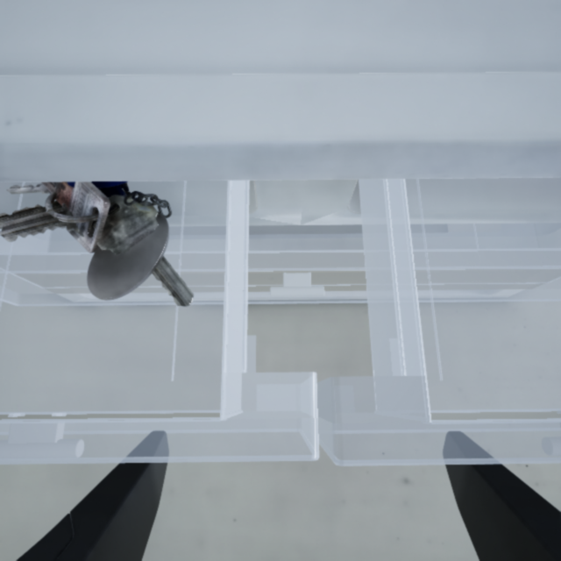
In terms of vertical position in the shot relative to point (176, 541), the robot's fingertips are further up.
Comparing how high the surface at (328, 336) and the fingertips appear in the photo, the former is higher.
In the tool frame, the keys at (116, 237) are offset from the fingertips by 7 cm to the left, 5 cm up and 6 cm forward.
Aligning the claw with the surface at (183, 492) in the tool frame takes 8 cm to the left and 15 cm down.
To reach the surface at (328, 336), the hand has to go right.
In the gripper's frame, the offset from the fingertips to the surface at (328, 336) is 3 cm to the right, 7 cm down and 18 cm forward.
